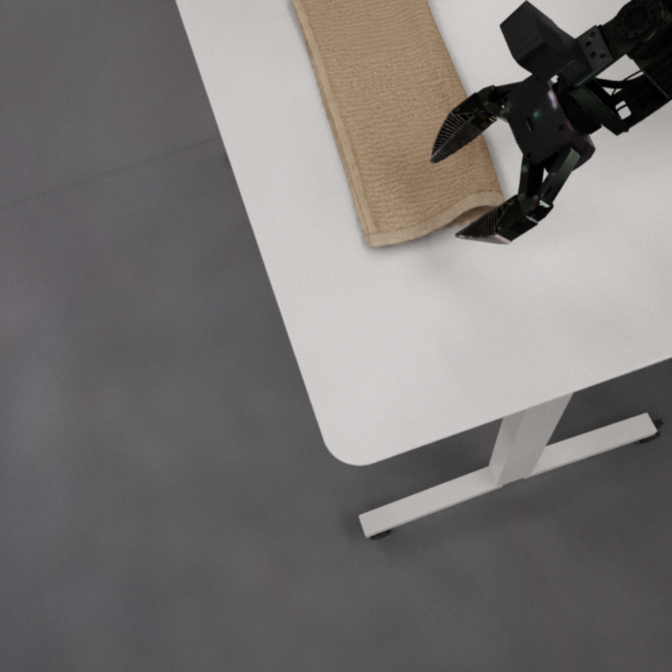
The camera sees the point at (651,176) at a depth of 0.8 m.
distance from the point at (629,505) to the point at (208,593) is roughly 0.8 m
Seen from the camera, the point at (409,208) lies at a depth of 0.8 m.
